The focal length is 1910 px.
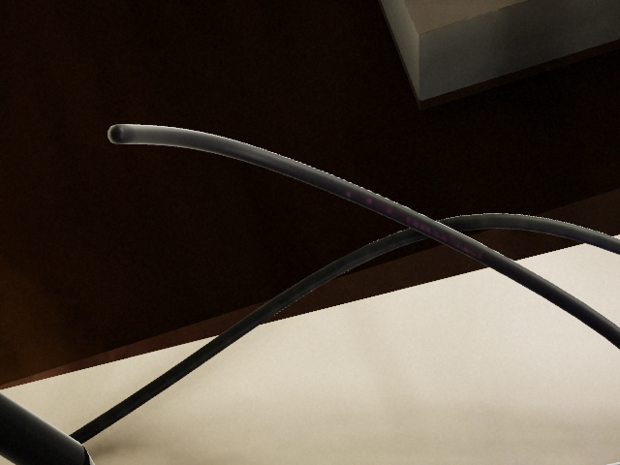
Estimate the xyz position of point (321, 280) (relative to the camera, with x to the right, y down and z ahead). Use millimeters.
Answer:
(5, 20, 798)

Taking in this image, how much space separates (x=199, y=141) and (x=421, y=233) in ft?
0.347

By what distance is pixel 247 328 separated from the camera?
805 mm

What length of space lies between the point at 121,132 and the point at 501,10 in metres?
1.075

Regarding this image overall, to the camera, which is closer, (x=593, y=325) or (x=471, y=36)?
(x=593, y=325)

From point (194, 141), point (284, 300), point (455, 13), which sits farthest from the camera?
point (455, 13)

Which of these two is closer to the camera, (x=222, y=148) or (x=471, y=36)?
(x=222, y=148)

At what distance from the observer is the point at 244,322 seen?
0.805m

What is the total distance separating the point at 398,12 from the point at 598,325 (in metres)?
1.065

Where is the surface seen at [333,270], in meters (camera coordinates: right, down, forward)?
(0.010, 0.016, 0.797)

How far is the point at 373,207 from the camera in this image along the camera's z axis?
777 mm

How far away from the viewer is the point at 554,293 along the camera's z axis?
29.98 inches

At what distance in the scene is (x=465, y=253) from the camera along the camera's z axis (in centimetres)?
77.2

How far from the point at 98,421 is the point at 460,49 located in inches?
40.04

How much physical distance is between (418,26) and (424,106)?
149 mm

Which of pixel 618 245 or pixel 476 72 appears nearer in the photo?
pixel 618 245

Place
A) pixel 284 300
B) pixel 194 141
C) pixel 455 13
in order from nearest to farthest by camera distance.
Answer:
1. pixel 194 141
2. pixel 284 300
3. pixel 455 13

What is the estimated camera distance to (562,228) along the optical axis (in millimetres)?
784

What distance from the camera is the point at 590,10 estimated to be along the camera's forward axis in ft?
5.839

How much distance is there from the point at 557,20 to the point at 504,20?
0.062m

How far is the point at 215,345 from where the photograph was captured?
807 mm

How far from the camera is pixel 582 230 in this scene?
0.785 m

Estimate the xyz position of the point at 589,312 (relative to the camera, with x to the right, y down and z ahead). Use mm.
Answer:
(111, 32, 757)
